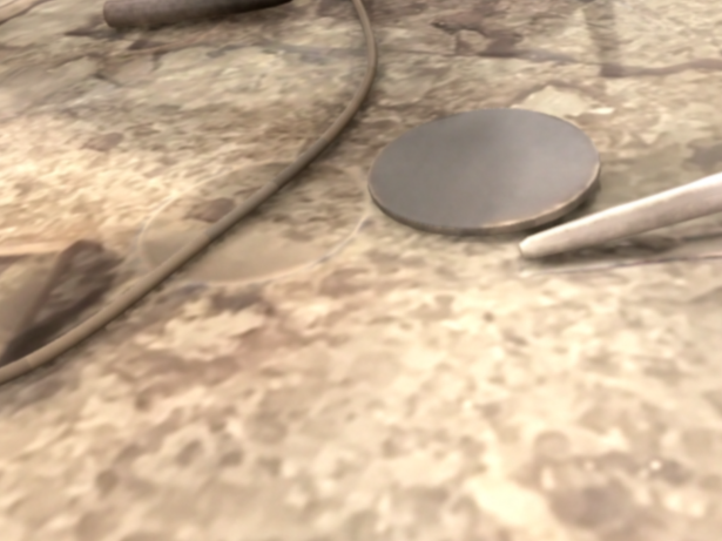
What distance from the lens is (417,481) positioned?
11.32 inches

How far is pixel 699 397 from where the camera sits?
29.8 centimetres

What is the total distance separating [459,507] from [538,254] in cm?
13.3

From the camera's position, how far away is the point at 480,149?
455 mm

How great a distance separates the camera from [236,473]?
11.92 inches

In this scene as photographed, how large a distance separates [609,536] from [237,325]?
0.17 meters

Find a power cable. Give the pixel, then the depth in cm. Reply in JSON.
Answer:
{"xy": [129, 297], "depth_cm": 39.1}

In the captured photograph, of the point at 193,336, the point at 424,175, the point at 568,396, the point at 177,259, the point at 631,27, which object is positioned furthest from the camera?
the point at 631,27

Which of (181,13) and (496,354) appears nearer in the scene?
(496,354)

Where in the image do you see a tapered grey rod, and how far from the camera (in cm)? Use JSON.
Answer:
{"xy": [128, 15], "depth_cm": 72.4}

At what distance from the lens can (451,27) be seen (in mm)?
631

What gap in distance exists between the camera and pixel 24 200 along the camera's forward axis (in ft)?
1.66

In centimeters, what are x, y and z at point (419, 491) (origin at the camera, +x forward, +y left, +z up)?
(28.4, -1.9, -7.1)

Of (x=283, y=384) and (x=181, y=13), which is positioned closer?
(x=283, y=384)

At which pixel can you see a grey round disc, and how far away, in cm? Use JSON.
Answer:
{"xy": [439, 167], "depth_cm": 44.7}

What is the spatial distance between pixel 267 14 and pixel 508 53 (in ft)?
0.78

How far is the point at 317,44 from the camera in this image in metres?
0.64

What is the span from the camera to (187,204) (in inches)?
18.52

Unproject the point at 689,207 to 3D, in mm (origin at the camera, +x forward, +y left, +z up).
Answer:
(365, -136, 26)

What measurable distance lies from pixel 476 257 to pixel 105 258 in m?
0.18
